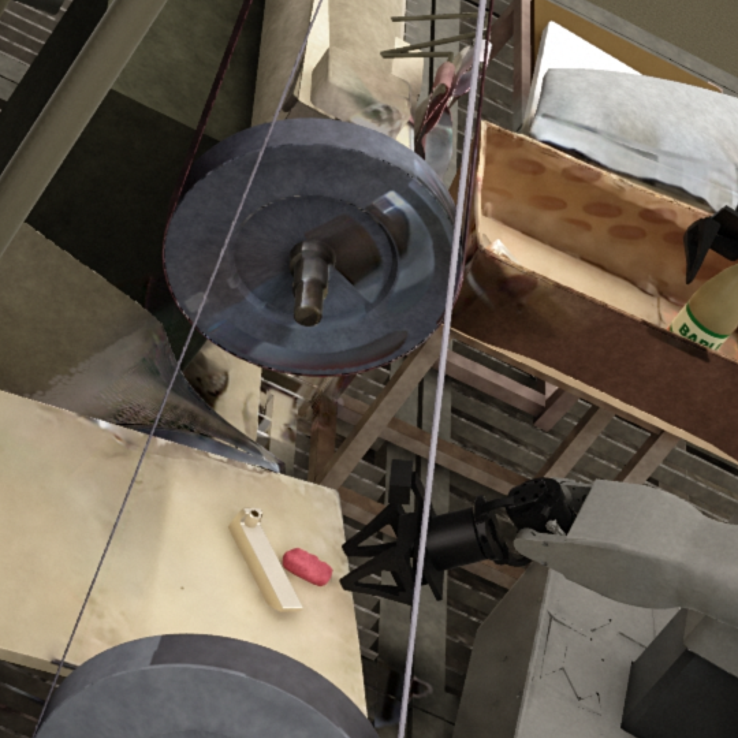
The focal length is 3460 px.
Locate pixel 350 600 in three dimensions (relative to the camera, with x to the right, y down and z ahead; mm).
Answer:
(-19, 242, 3621)

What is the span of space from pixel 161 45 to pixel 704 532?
901mm

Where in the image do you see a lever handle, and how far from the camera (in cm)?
(267, 576), 354.7 cm

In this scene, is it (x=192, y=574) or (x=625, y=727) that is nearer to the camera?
(x=192, y=574)

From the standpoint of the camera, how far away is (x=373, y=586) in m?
3.586

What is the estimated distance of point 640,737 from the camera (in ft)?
12.873

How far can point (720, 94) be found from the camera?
4.499 m

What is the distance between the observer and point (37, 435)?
354.4cm

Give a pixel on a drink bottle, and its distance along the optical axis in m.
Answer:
(716, 324), 4.143 m

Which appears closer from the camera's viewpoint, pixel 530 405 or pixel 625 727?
pixel 625 727

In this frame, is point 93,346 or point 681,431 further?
point 681,431

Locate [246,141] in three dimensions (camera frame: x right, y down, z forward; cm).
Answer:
(-12.8, -23.7, 360.7)

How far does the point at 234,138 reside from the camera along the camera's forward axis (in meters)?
3.623

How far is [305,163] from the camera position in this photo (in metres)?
3.598

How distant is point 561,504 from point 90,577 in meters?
0.485

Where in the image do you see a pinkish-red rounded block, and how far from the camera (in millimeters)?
[299, 566], 3593 millimeters

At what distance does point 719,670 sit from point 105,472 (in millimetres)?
757

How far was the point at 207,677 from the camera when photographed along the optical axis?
117.25 inches

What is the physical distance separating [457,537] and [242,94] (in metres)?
0.666

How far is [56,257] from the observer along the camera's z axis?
381.3 cm
